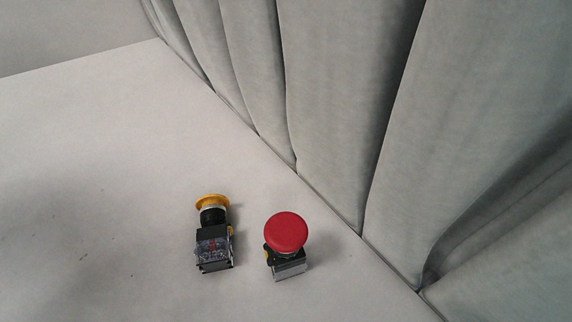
Operator: Tell me: pixel [359, 95] or the yellow button at [208, 246], which is nearer the camera?
Robot: pixel [359, 95]
Operator: Is pixel [68, 156] located more distant from the camera compared to pixel [199, 321]? (Y/N)
Robot: Y
Operator: Where along the depth axis is pixel [363, 56], counting from the camera?
Robot: approximately 0.162 m
Operator: How far away from the viewer does pixel [367, 115] sit?
Robot: approximately 0.192 m
Operator: 0.85 m — is pixel [98, 175] closer than that to the camera? (Y/N)
Robot: Y
Operator: Camera distance of pixel [561, 82]?
Robot: approximately 0.096 m
